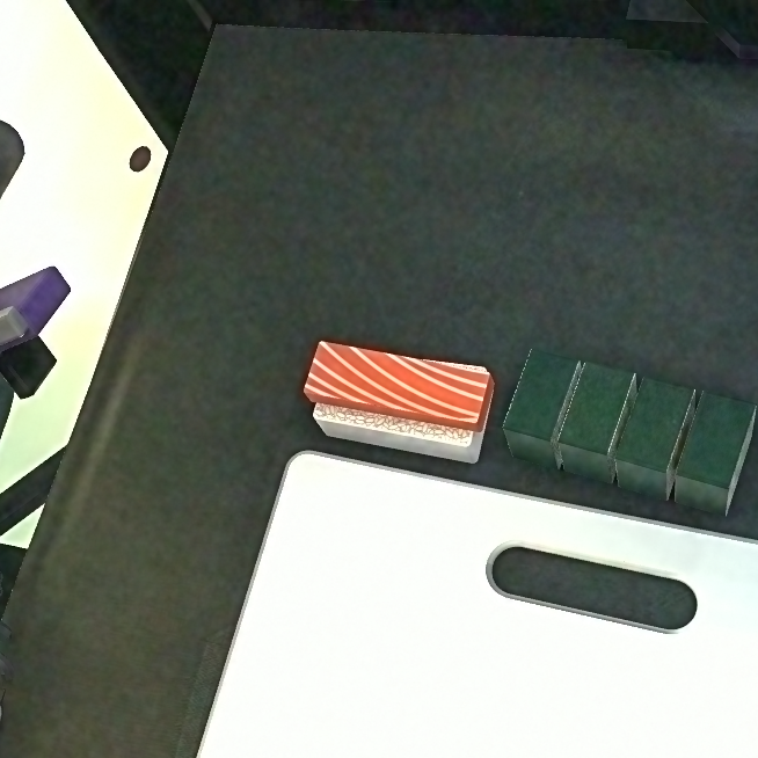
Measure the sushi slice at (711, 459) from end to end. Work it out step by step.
Actual size ≈ 4.7 cm
Endpoints: (696, 507), (731, 397)
Size in pixels = √((731 - 696)² + (507 - 397)²) = 115 px
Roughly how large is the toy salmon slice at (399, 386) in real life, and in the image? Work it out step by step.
Actual size ≈ 7.9 cm
Endpoints: (309, 370), (488, 403)
Size in pixels = √((488 - 309)² + (403 - 370)²) = 182 px
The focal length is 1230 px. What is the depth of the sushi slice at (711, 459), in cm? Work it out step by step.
Depth = focal length × actual size / size in pixels = 1230 × 4.7 / 115 = 50.3 cm
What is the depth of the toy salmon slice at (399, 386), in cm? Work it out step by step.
Depth = focal length × actual size / size in pixels = 1230 × 7.9 / 182 = 53.4 cm
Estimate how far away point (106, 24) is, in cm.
107.3
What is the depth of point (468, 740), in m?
0.481
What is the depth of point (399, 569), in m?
0.512
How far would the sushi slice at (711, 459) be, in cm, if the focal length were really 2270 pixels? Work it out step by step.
Depth = focal length × actual size / size in pixels = 2270 × 4.7 / 115 = 92.8 cm
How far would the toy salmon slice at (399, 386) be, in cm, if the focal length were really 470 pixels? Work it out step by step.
Depth = focal length × actual size / size in pixels = 470 × 7.9 / 182 = 20.4 cm
